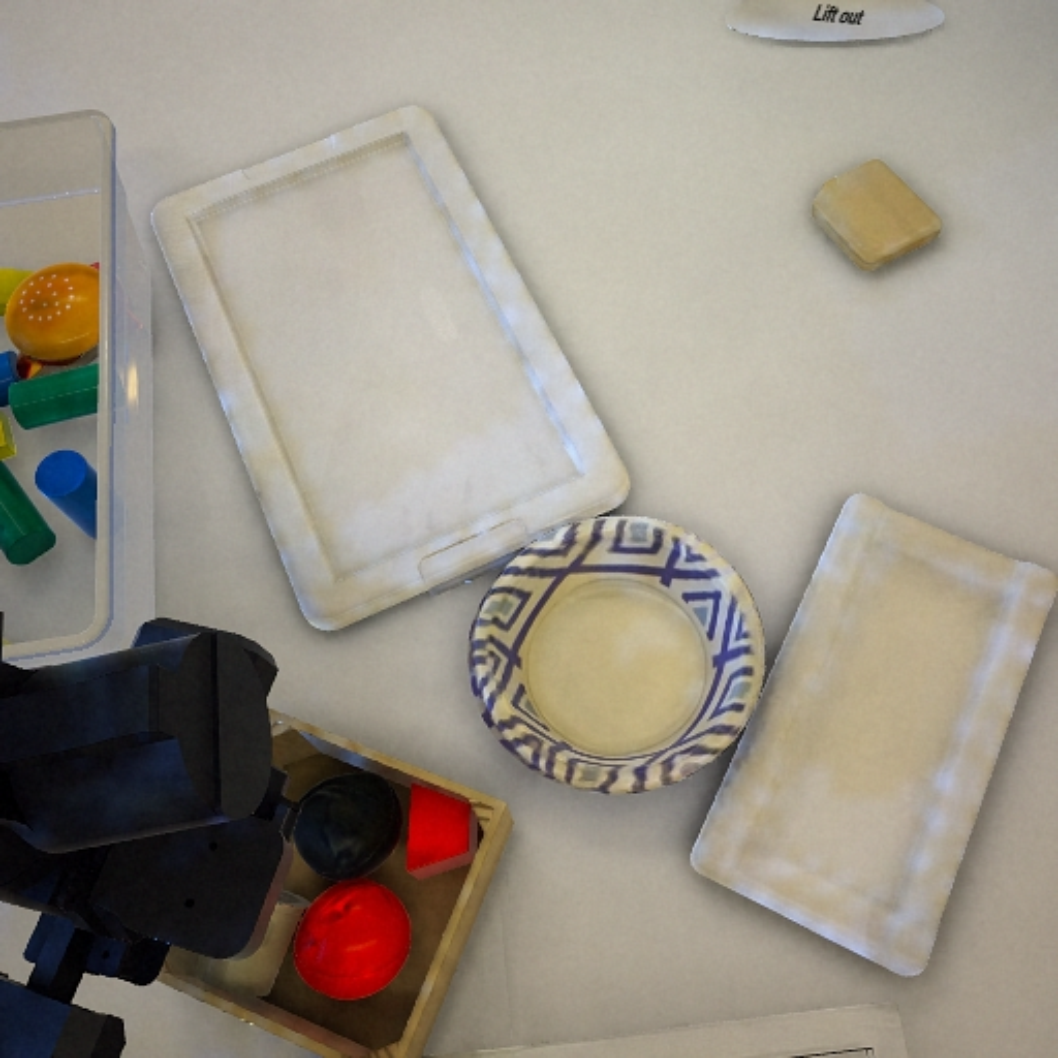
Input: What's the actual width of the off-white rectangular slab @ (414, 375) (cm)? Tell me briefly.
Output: It measures about 20.4 centimetres.
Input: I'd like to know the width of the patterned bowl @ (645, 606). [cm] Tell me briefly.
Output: Around 15.2 centimetres across.
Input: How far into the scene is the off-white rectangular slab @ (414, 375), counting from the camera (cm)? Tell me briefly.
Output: About 68.1 centimetres.
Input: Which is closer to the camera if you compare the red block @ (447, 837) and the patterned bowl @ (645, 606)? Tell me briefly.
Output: The red block.
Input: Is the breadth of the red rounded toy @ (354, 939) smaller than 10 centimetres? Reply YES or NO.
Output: YES
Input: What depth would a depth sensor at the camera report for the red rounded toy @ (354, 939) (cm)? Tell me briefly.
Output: It's about 51.4 centimetres away.
